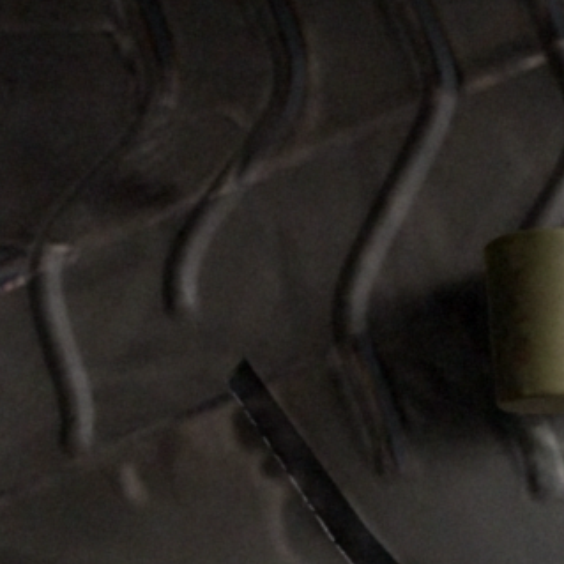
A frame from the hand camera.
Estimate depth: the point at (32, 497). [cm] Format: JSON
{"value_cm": 15.4}
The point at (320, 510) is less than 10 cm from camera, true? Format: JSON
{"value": false}
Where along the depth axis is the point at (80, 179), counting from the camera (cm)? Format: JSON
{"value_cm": 16.3}
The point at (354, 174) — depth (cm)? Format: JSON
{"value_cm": 15.7}
